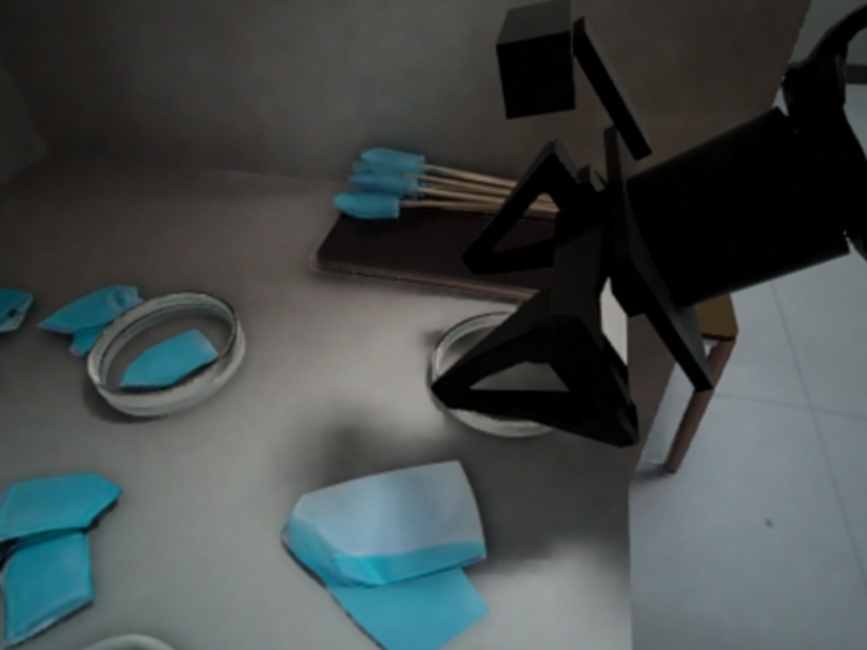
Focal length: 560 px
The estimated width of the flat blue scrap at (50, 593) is 0.036 m.
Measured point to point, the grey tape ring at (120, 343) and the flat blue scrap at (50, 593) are 0.146 m apart.
